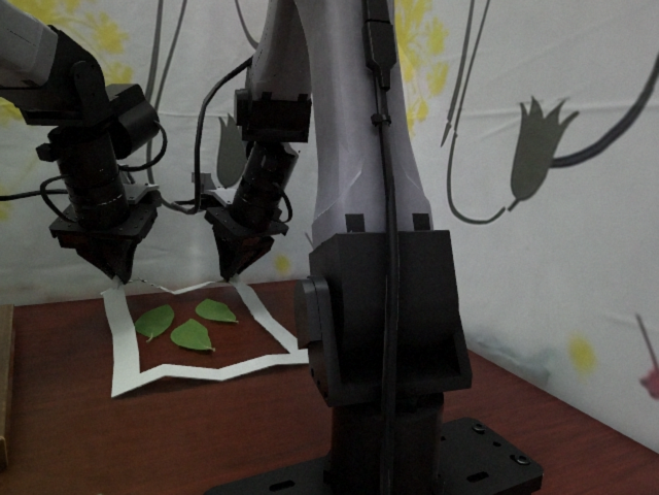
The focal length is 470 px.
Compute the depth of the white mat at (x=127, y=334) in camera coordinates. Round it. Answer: From the viewpoint of this photo, the white mat at (x=127, y=334) is 53cm away.
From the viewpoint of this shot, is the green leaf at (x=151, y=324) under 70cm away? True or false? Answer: True
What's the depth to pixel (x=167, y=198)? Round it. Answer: From the viewpoint of this photo, pixel (x=167, y=198) is 70cm away.
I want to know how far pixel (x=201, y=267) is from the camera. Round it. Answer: The depth of pixel (x=201, y=267) is 73cm.
